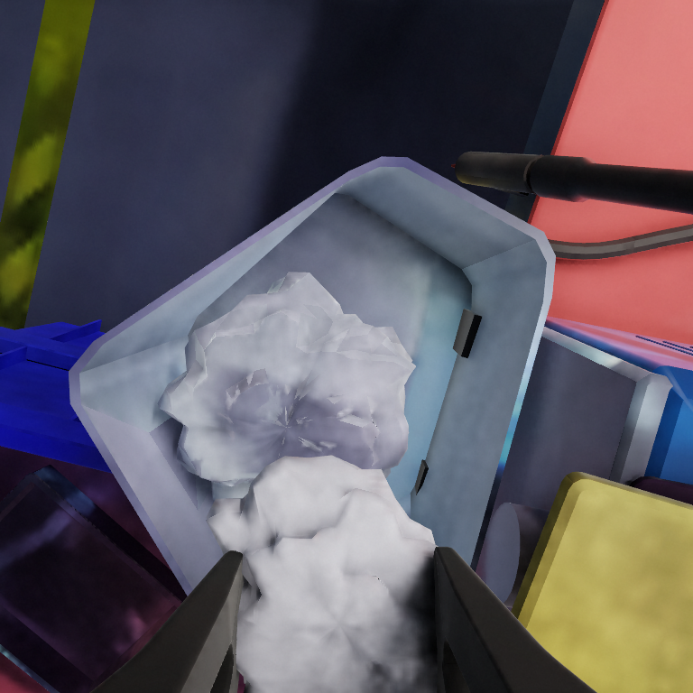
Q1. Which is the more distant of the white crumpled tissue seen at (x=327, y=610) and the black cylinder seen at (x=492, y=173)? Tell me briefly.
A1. The black cylinder is the more distant one.

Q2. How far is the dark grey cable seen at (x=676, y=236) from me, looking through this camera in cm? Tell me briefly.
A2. Roughly 20.8 centimeters.

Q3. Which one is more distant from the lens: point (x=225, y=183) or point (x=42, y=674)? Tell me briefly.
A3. Point (x=225, y=183) sits farther back.

